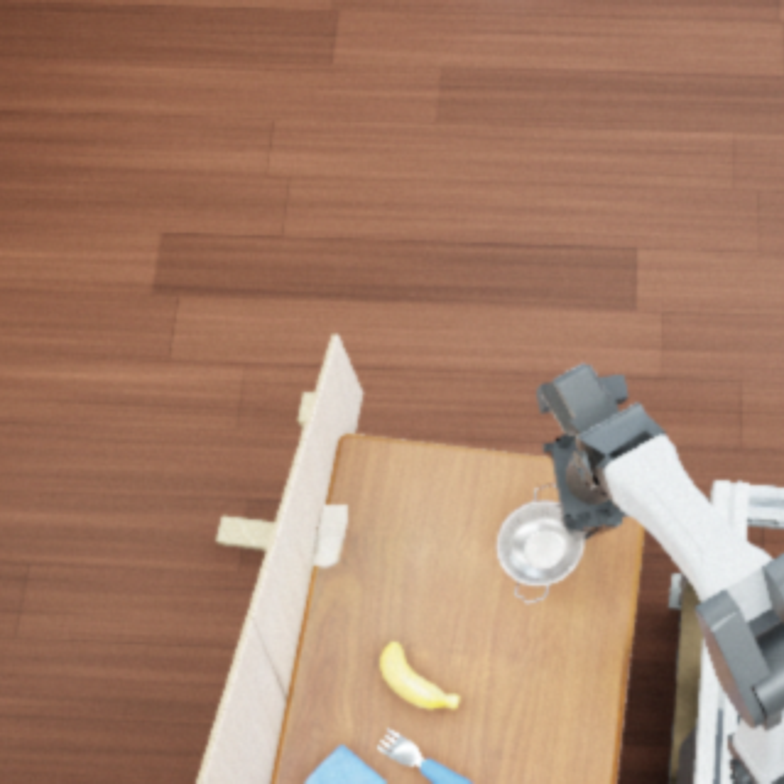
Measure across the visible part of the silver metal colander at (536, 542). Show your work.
Physical size: about 9.2 cm
Edge pixels: (510, 514), (566, 575)
Apparent size = sqrt((566 - 510)^2 + (575 - 514)^2) = 83 px
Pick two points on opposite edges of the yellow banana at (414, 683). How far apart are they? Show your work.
Physical size: about 8.5 cm
Edge pixels: (382, 655), (440, 706)
Apparent size = sqrt((440 - 382)^2 + (706 - 655)^2) = 77 px
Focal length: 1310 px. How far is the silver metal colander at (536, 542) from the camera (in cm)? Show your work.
Depth = focal length * physical size / apparent size = 1310 * 9.2 / 83 = 145.2 cm
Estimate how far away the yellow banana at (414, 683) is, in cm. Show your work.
Depth = focal length * physical size / apparent size = 1310 * 8.5 / 77 = 144.6 cm
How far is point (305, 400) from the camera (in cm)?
148.3
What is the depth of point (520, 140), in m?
2.407
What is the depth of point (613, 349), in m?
2.260
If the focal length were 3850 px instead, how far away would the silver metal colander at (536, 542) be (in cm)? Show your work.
Depth = focal length * physical size / apparent size = 3850 * 9.2 / 83 = 426.7 cm
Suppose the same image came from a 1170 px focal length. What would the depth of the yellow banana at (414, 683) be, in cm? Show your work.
Depth = focal length * physical size / apparent size = 1170 * 8.5 / 77 = 129.2 cm
